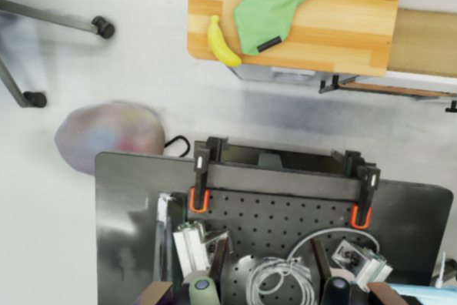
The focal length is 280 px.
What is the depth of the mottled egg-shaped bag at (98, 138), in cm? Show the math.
Actual span ≈ 38.7 cm
Edge pixels: (57, 148), (162, 125)
Apparent span = √((162 - 57)² + (148 - 125)²) = 107 px
Depth = focal length · actual span / apparent span = 280 · 38.7 / 107 = 101.3 cm
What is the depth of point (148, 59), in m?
1.082
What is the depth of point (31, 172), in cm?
117.9
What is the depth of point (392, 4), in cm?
52.6
